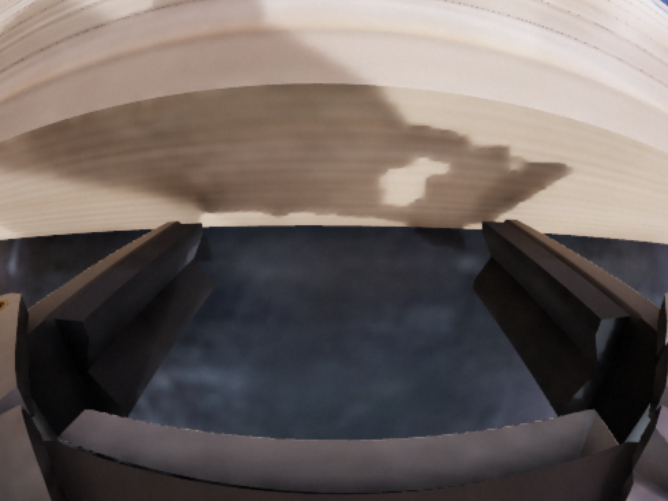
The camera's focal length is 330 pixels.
Is the spot at 264,249 out past 8 cm from the camera? (Y/N) Answer: Y.
From the camera, how far is the tan plank at 459,112? Answer: 5.8 cm.
Where along the depth axis is the spot at 635,242, counting from the camera? Answer: 11.9 cm.
Could you figure out which of the spot at 578,213 and the spot at 414,90 is farther away? Answer: The spot at 578,213.
Camera-to-spot at 241,371 range? Answer: 10.1 cm.
Please report the distance between the lens and the spot at 282,290. Answer: 11.0 cm.
i need the depth for the spot at 570,18 Answer: 7.1 cm.
